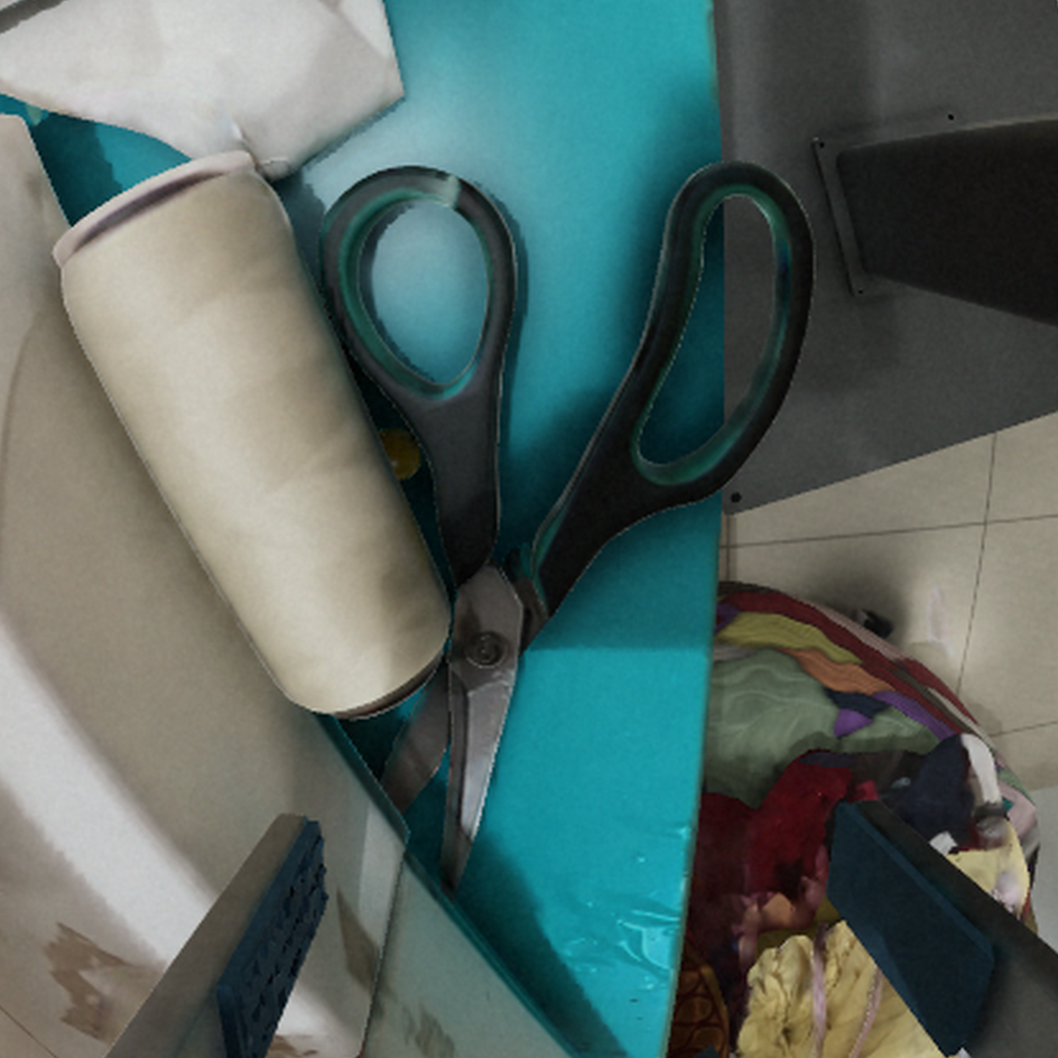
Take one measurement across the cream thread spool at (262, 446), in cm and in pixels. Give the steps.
Actual size ≈ 4.9 cm
Edges: (163, 496), (361, 397)
Size in the image = √((361 - 163)² + (496 - 397)²) = 221 px
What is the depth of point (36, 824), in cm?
13.2
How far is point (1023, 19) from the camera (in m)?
0.645
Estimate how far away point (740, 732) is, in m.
0.829
